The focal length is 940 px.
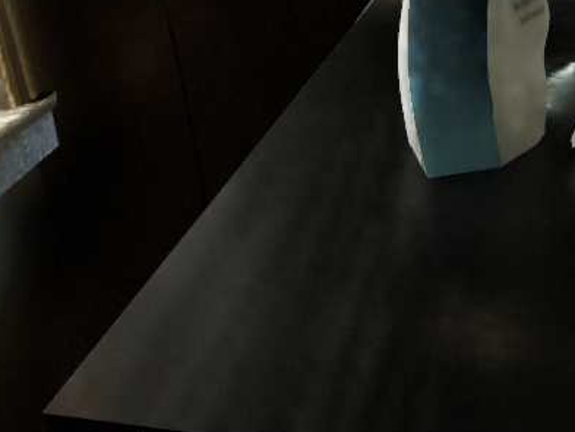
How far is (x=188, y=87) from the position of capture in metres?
1.58

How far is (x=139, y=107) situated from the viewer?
1.41 meters

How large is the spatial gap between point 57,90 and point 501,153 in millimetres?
917

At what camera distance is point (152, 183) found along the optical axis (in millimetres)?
1464

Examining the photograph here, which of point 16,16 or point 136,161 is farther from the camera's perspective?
point 136,161

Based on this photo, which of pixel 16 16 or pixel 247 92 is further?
pixel 247 92

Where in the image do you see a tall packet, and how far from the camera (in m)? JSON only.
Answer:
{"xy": [493, 59], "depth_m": 0.352}

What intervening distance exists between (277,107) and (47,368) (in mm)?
974

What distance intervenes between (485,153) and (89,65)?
98.1cm

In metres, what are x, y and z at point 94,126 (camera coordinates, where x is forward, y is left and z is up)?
(1.286, 0.262, 0.122)

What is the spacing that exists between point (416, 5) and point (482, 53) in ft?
0.10

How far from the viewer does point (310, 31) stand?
225.1cm

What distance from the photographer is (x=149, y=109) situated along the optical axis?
144.5cm

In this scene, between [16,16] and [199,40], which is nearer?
[16,16]

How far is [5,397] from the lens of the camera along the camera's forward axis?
1113 millimetres

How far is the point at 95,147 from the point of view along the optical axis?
1.29 m

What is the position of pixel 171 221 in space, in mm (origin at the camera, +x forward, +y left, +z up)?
(1536, 187, -9)

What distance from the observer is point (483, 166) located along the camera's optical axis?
0.37 metres
